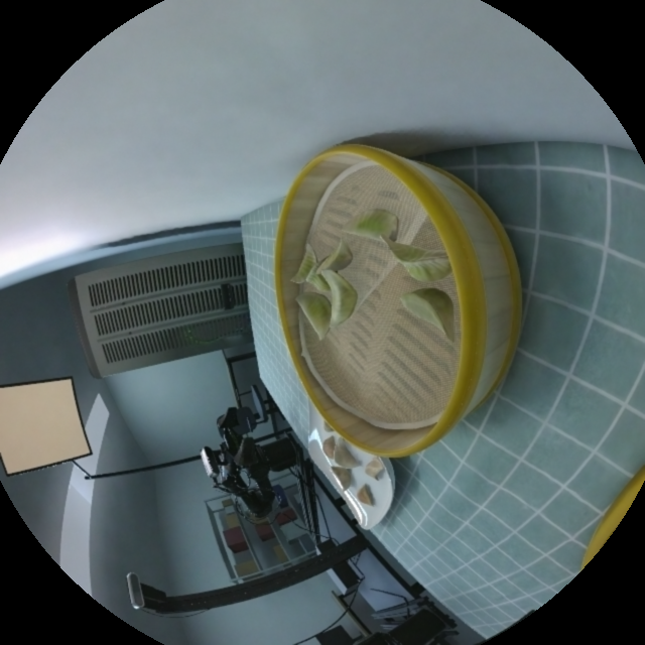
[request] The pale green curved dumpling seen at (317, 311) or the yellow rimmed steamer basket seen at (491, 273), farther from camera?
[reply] pale green curved dumpling
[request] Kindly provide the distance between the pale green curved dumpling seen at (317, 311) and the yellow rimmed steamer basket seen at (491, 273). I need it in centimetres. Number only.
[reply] 20.0
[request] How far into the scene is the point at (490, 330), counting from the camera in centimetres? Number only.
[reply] 9.9
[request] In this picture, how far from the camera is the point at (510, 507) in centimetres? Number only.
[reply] 12.8
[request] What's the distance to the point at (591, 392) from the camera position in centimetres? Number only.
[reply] 7.9
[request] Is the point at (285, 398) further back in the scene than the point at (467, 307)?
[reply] yes
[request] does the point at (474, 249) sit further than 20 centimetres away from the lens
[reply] no
